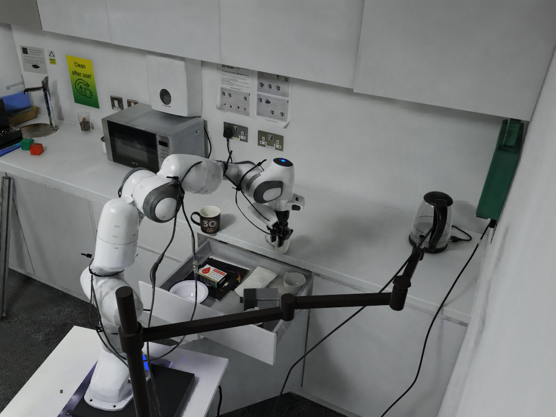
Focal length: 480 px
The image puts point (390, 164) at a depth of 7.3 feet.
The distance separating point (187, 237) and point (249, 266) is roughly 1.0 feet.
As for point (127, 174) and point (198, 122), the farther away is point (198, 122).
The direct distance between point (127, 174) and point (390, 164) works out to 4.1 feet.
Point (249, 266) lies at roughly 7.3 feet from the camera.
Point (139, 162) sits 8.2 feet from the camera.
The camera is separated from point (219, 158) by 8.7 feet.
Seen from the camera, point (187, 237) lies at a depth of 7.2 feet.
